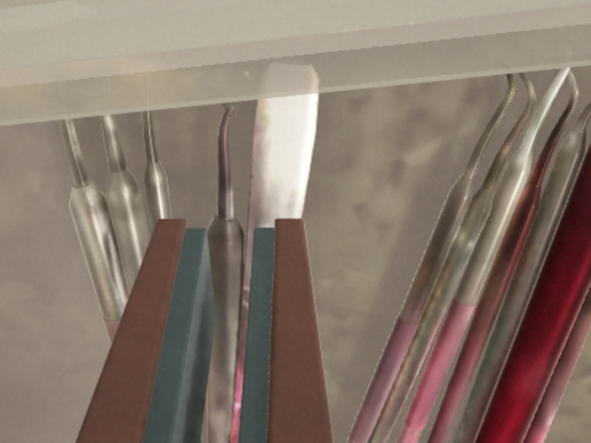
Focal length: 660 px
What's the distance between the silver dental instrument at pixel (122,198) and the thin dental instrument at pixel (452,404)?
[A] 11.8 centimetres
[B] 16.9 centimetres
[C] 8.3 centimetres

[C] 8.3 centimetres

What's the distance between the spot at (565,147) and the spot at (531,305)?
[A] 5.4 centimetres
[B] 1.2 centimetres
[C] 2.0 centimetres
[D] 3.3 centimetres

[D] 3.3 centimetres

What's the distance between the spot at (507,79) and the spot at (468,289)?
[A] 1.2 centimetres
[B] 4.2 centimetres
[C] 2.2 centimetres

[B] 4.2 centimetres

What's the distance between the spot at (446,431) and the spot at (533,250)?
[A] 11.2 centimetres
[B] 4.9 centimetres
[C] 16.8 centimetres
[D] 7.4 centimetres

[B] 4.9 centimetres

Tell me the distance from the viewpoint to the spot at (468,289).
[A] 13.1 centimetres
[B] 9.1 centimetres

[A] 13.1 centimetres

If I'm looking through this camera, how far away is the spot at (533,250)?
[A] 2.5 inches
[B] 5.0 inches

[B] 5.0 inches

